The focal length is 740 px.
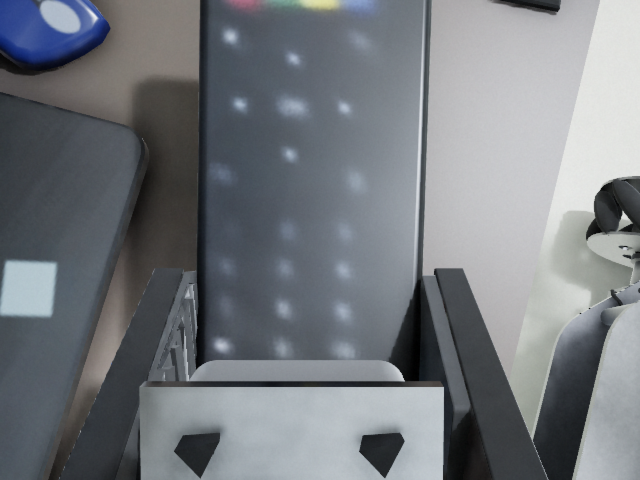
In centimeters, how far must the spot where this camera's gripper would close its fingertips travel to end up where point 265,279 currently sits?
1.5

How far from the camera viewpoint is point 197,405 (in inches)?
2.59

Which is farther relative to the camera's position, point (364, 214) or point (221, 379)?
point (364, 214)

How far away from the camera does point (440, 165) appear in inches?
10.05

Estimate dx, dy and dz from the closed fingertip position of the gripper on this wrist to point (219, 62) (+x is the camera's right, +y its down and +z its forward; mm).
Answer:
(-22, -62, 5)

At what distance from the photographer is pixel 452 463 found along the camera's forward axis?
13.2 centimetres

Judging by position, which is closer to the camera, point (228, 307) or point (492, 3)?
point (228, 307)

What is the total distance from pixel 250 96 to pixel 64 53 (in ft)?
0.36

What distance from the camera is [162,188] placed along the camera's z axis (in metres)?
0.25

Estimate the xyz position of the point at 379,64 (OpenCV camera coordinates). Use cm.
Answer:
(1.4, -4.2, 17.8)

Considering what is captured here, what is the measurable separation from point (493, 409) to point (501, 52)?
172 millimetres

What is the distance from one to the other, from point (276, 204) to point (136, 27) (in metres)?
0.13

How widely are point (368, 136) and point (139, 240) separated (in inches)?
4.22

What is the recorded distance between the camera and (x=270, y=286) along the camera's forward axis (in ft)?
0.55

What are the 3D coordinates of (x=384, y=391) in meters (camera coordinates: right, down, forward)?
(0.006, 0.013, 0.066)

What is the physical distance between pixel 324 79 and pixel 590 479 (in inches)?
25.30

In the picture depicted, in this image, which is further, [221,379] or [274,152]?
[274,152]

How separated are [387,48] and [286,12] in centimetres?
2.6

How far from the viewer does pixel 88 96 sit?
25.8 centimetres

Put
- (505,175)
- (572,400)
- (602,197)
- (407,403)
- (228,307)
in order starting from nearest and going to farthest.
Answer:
1. (407,403)
2. (228,307)
3. (505,175)
4. (572,400)
5. (602,197)

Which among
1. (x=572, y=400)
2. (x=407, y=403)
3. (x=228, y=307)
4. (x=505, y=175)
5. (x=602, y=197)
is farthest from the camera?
(x=602, y=197)

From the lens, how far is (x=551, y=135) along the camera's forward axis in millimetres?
258

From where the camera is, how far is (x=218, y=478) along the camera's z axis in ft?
0.22

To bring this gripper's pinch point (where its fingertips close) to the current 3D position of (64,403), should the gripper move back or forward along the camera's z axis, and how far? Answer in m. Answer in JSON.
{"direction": "forward", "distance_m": 0.056}

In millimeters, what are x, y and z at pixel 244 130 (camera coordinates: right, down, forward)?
(-18, -26, 174)

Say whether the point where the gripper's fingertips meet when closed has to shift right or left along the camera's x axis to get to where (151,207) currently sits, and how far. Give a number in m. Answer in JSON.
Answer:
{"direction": "left", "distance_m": 0.055}

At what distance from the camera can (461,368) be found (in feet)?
0.44
